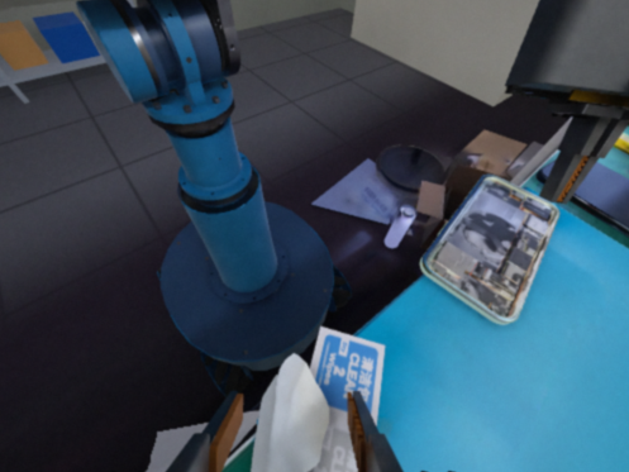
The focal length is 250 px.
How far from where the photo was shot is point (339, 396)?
154 mm

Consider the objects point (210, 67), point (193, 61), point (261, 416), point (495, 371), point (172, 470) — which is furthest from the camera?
point (210, 67)

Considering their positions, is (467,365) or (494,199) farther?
(494,199)

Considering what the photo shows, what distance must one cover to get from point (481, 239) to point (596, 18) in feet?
0.498

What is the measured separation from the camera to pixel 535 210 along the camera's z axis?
242mm

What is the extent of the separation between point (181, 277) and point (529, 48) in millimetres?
873

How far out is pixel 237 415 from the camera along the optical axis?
12.6 centimetres

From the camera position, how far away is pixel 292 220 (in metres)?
0.934

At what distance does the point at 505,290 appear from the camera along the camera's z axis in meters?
0.195

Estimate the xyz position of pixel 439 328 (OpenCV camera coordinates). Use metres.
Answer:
(0.087, 0.065, 0.182)

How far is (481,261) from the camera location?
0.212m

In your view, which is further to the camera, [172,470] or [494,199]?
[494,199]

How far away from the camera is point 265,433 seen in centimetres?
14.3

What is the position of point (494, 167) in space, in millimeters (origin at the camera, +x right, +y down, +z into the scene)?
(844, -324, 1215)

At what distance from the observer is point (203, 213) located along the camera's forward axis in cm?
46.8

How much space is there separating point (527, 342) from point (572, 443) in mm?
54

